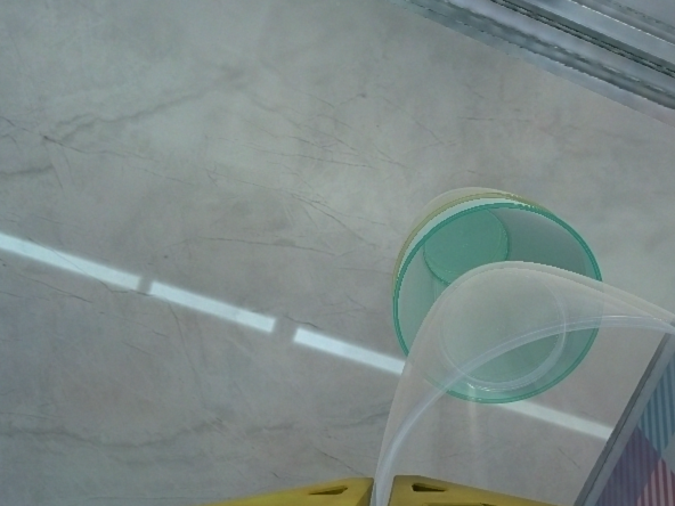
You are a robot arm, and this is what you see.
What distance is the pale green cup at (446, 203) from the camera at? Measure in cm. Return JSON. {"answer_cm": 16.1}
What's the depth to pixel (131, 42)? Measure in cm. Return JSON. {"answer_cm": 28.3}
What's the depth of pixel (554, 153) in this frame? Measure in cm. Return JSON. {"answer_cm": 24.9}
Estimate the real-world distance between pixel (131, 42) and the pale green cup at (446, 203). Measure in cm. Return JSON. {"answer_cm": 22.8}
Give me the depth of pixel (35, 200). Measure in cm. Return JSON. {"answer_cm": 32.0}
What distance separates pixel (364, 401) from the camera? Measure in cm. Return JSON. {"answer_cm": 31.7}
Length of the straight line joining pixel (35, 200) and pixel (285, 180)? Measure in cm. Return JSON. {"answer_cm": 15.8}
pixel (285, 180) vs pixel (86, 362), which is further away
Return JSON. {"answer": "pixel (86, 362)"}
